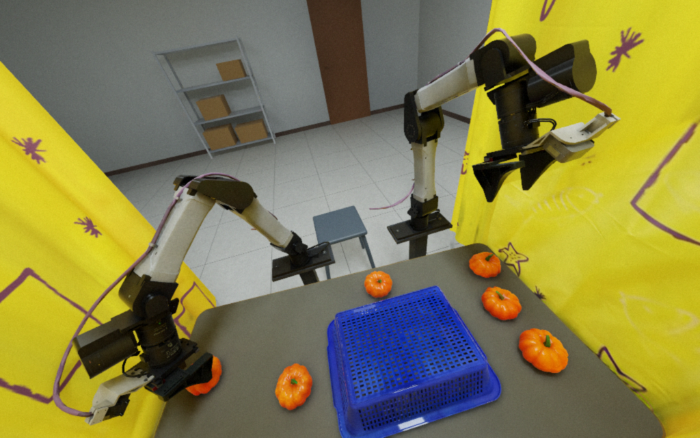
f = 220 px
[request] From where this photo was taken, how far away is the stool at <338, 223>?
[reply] 56.0 inches.
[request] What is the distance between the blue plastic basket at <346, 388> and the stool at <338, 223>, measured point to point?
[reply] 40.8 inches.
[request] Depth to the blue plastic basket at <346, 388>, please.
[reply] 17.0 inches.
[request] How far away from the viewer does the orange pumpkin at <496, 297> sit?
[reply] 22.5 inches.
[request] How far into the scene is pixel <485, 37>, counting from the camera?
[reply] 14.7 inches.
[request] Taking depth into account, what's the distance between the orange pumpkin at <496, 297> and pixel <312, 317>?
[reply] 19.5 inches.
